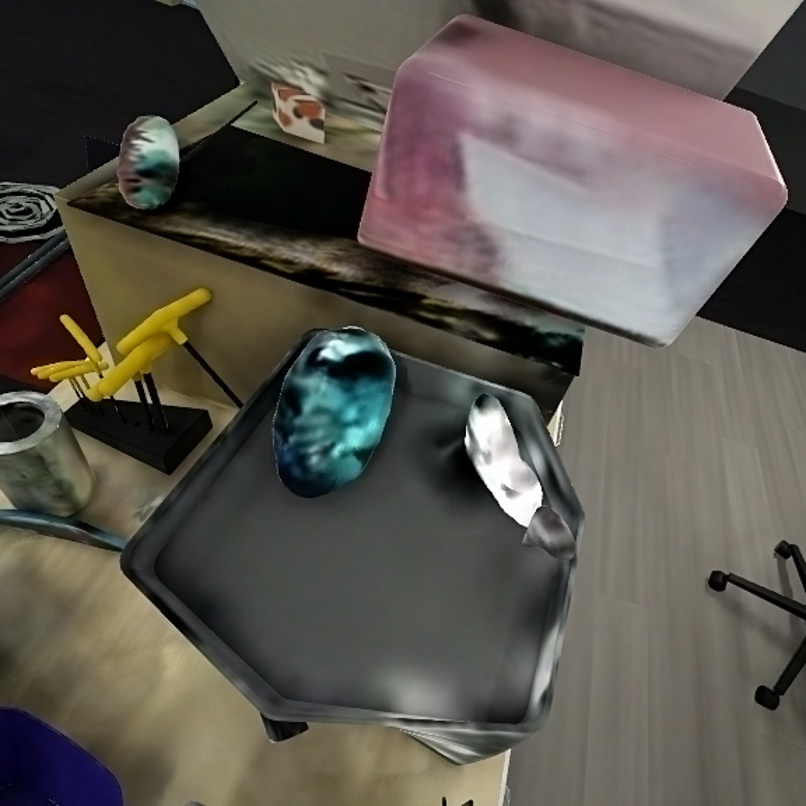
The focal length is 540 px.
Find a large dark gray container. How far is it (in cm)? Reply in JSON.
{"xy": [463, 620], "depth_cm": 51.9}
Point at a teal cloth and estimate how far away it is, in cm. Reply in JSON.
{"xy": [342, 391], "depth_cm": 53.9}
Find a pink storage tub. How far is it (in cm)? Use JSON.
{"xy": [546, 146], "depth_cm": 56.1}
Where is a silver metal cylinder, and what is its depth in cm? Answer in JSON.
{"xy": [30, 441], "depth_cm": 63.0}
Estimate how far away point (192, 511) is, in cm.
51.1
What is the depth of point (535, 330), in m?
0.70
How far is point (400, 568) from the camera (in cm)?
53.1
